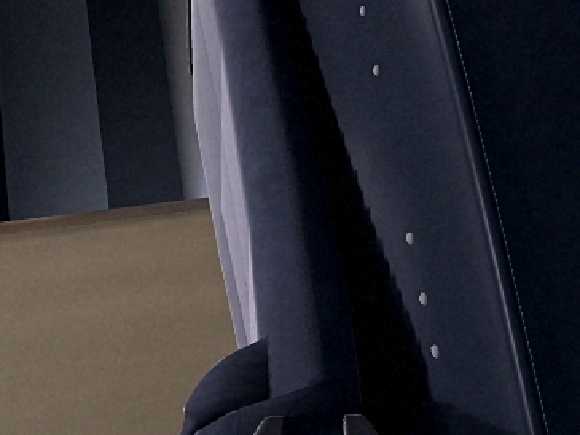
From the lens, point <461, 177> is about 10 centimetres away.
The vector from the dark grey cloth at <293, 274> to point <117, 297> has a length of 35 centimetres.
Of point <117, 297> and point <450, 270>, the one farther from the camera is point <117, 297>.
From the lens, the dark grey cloth at <293, 274> is about 12 centimetres away.
The 3D distance between point <80, 266> and point <450, 270> comes to 37 centimetres.
The actual distance between point <461, 177> and point <35, 346> is close to 38 centimetres.
